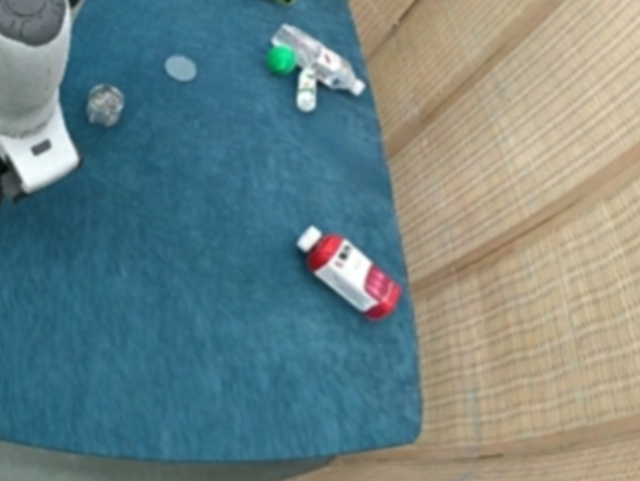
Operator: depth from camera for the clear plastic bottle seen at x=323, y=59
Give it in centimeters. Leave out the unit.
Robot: 89.0
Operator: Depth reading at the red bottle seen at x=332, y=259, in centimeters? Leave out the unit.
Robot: 68.1
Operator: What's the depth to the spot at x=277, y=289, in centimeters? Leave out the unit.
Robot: 67.9
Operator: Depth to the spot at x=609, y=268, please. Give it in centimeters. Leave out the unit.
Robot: 75.6
